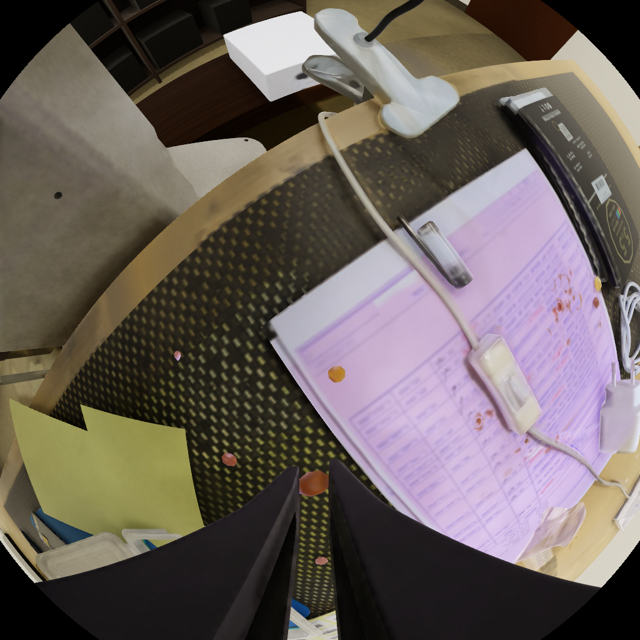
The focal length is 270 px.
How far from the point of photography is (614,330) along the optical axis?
13.0 centimetres

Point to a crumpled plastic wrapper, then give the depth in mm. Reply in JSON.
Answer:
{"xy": [549, 514], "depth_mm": 118}

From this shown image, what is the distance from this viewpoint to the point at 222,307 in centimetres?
12.4

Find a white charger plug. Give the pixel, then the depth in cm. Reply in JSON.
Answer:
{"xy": [613, 389], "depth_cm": 11.1}

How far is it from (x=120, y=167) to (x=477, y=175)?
0.19 m

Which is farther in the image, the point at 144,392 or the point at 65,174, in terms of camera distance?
the point at 144,392

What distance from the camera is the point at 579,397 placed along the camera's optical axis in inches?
4.90

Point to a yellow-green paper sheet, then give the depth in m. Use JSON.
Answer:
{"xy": [107, 494], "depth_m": 0.112}

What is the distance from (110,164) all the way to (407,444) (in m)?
0.20

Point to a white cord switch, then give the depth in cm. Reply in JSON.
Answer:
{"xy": [489, 364], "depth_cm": 11.0}

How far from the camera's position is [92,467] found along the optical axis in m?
0.11

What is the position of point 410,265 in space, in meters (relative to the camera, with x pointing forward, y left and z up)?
(0.122, -0.043, 0.026)

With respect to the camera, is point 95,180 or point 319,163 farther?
point 319,163

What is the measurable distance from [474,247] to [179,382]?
0.17 m

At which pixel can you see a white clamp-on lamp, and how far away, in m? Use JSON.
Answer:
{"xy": [386, 82], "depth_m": 0.112}

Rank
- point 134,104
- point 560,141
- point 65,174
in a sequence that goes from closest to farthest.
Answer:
point 65,174
point 560,141
point 134,104

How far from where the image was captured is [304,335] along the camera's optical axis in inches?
4.72

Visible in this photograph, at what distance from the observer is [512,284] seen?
0.12 m

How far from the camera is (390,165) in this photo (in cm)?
12.6

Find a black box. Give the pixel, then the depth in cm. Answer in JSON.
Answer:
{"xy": [569, 147], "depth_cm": 11.0}

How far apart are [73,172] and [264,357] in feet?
0.40

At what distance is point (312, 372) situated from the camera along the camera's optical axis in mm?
120

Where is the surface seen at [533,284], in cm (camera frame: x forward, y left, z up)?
(12.3, -12.7, 2.1)
